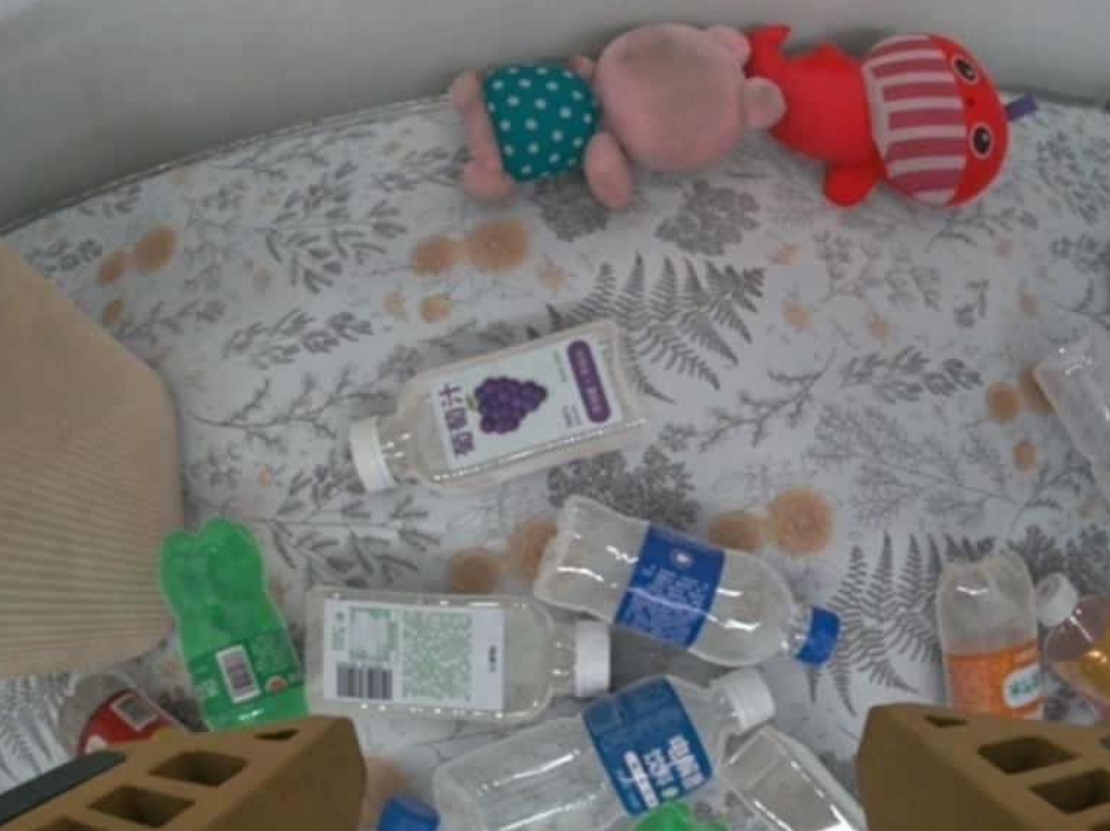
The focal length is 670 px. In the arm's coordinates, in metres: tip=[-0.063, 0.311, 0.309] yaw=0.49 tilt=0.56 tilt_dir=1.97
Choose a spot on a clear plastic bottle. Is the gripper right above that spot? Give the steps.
Clear plastic bottle: at (1004, 620)
Going straight down, the gripper lands at: (581, 650)
Error right in the image ≈ 0.225 m
Error up in the image ≈ 0.001 m
Image right, in the arm's axes = (cos(yaw), sin(yaw)) = (cos(0.49), sin(0.49)) = (0.882, 0.471)
Image up, in the arm's axes = (-sin(yaw), cos(yaw)) = (-0.471, 0.882)
Move = error right × image right + error up × image up = 0.225 × (0.882, 0.471) + 0.001 × (-0.471, 0.882) = (0.198, 0.107) m
New position = tip + move = (-0.063, 0.311) + (0.198, 0.107) = (0.135, 0.418) m
Length of the move = √(0.198² + 0.107²) = 0.225 m
Lined up (within 0.02 m)? 0.225 ≥ 0.02, so no
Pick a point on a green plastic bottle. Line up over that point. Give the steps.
Green plastic bottle: at (215, 582)
Going straight down, the gripper lands at: (581, 650)
Error right in the image ≈ -0.187 m
Error up in the image ≈ 0.026 m
Image right, in the arm's axes = (cos(yaw), sin(yaw)) = (cos(0.49), sin(0.49)) = (0.882, 0.471)
Image up, in the arm's axes = (-sin(yaw), cos(yaw)) = (-0.471, 0.882)
Move = error right × image right + error up × image up = -0.187 × (0.882, 0.471) + 0.026 × (-0.471, 0.882) = (-0.177, -0.065) m
New position = tip + move = (-0.063, 0.311) + (-0.177, -0.065) = (-0.240, 0.246) m
Length of the move = √((-0.177)² + (-0.065)²) = 0.189 m
Lined up before the move (within 0.02 m)? 0.189 ≥ 0.02, so no
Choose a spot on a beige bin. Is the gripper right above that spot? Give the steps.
Beige bin: at (32, 513)
Going straight down, the gripper lands at: (581, 650)
Error right in the image ≈ -0.232 m
Error up in the image ≈ 0.045 m
Image right, in the arm's axes = (cos(yaw), sin(yaw)) = (cos(0.49), sin(0.49)) = (0.882, 0.471)
Image up, in the arm's axes = (-sin(yaw), cos(yaw)) = (-0.471, 0.882)
Move = error right × image right + error up × image up = -0.232 × (0.882, 0.471) + 0.045 × (-0.471, 0.882) = (-0.226, -0.070) m
New position = tip + move = (-0.063, 0.311) + (-0.226, -0.070) = (-0.289, 0.241) m
Length of the move = √((-0.226)² + (-0.070)²) = 0.237 m
Lined up (within 0.02 m)? 0.237 ≥ 0.02, so no
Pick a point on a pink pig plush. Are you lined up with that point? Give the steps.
Pink pig plush: at (690, 79)
Going straight down, the gripper lands at: (581, 650)
Error right in the image ≈ 0.064 m
Error up in the image ≈ 0.317 m
Image right, in the arm's axes = (cos(yaw), sin(yaw)) = (cos(0.49), sin(0.49)) = (0.882, 0.471)
Image up, in the arm's axes = (-sin(yaw), cos(yaw)) = (-0.471, 0.882)
Move = error right × image right + error up × image up = 0.064 × (0.882, 0.471) + 0.317 × (-0.471, 0.882) = (-0.093, 0.310) m
New position = tip + move = (-0.063, 0.311) + (-0.093, 0.310) = (-0.156, 0.621) m
Length of the move = √((-0.093)² + 0.310²) = 0.324 m
Lined up (within 0.02 m)? 0.324 ≥ 0.02, so no
